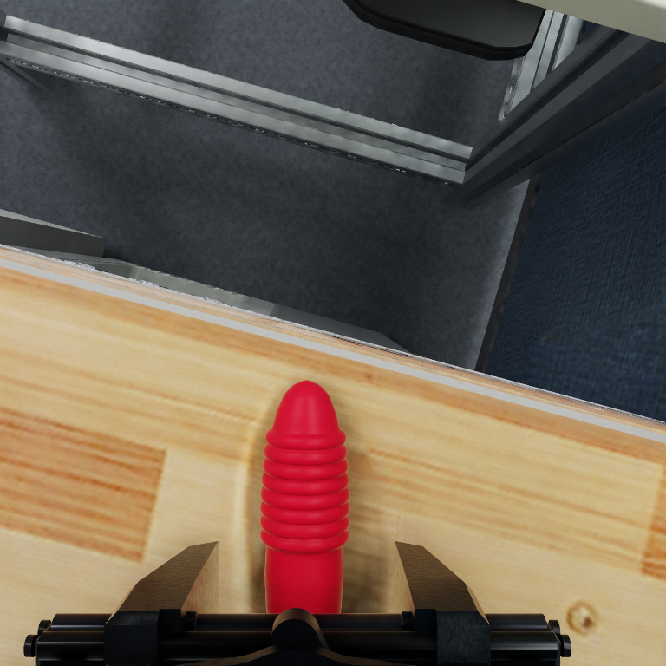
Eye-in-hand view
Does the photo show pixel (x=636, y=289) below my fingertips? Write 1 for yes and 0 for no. 0.
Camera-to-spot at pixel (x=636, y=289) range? Around 17.6 inches.
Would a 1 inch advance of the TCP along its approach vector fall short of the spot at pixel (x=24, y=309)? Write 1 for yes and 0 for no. 0
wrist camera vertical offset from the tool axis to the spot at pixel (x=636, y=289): It's 3.2 inches up.
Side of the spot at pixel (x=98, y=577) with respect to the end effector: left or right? From what I can see, left.
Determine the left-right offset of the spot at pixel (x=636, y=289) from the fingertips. Should be 7.1 inches right.
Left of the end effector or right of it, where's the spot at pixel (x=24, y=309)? Left, no doubt.
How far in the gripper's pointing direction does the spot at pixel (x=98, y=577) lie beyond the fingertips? 0.6 inches more.
